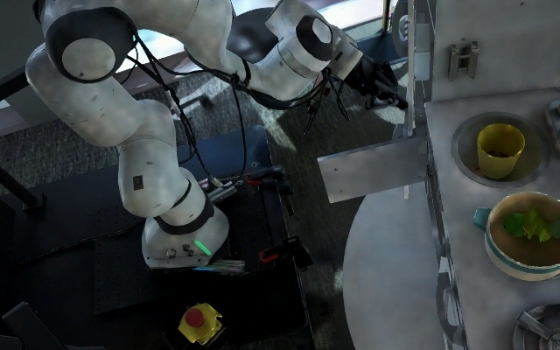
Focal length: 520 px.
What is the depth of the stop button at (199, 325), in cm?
107.9
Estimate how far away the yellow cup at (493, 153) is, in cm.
92.7
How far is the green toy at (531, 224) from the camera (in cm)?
78.8
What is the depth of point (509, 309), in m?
0.78
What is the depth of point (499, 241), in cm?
80.9
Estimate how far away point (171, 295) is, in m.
1.26
